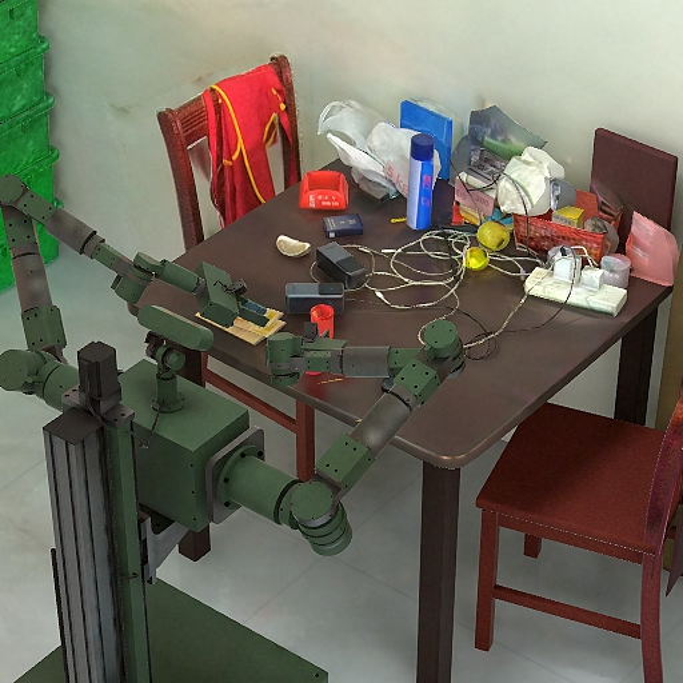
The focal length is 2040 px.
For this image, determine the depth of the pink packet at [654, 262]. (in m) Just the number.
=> 4.56
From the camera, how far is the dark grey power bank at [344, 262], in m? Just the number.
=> 4.55
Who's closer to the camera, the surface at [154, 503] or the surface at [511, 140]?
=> surface at [154, 503]
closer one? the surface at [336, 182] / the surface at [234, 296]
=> surface at [234, 296]
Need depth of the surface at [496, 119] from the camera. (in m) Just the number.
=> 4.71
